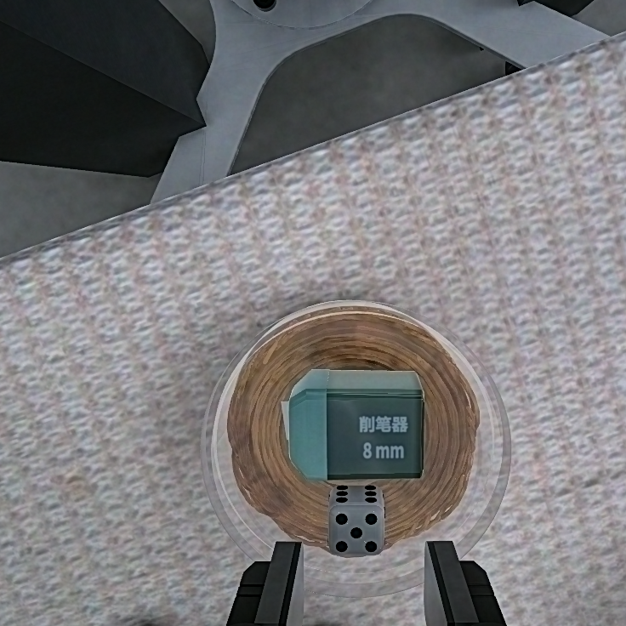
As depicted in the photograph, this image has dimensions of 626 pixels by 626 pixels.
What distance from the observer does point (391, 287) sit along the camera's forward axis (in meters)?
0.248

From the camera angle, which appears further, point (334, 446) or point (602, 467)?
point (602, 467)

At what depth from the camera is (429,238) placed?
9.63 inches

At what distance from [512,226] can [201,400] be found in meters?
0.133

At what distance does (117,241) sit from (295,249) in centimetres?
6.5

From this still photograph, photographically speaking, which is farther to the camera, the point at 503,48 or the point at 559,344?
the point at 503,48

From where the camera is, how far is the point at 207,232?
249mm

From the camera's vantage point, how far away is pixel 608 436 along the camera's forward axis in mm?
253

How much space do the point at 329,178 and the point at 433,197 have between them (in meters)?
0.038

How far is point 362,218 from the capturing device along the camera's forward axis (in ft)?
0.804

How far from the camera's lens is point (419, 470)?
166 millimetres

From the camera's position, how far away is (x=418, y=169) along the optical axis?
241 millimetres

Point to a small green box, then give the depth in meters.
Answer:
(363,414), 0.165 meters

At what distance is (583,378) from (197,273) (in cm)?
15.0

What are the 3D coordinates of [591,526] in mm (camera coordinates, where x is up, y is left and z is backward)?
(-84, -110, -259)

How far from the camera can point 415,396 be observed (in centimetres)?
16.3

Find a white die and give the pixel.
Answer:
(347, 534)

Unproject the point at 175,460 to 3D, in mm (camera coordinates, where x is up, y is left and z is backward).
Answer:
(-57, 53, -264)

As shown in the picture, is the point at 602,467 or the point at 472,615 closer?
the point at 472,615
